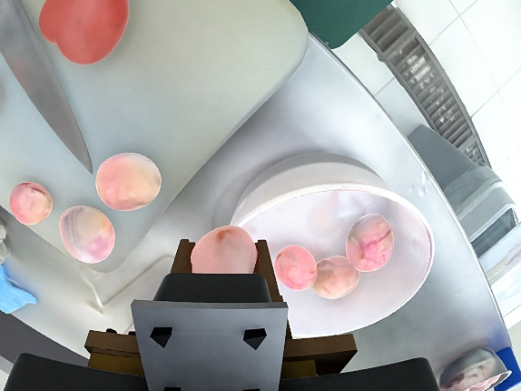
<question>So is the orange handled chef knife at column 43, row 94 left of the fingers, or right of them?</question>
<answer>Left.</answer>
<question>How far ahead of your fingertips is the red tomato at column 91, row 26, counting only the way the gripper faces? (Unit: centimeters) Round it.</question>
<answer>5 centimeters.</answer>
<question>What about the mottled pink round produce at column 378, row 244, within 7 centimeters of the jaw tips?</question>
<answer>No.</answer>
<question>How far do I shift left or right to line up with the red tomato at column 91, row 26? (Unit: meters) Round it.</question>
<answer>Left: 0.07 meters.</answer>
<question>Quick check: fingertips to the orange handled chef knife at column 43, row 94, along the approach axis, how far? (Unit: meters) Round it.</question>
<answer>0.10 meters.</answer>
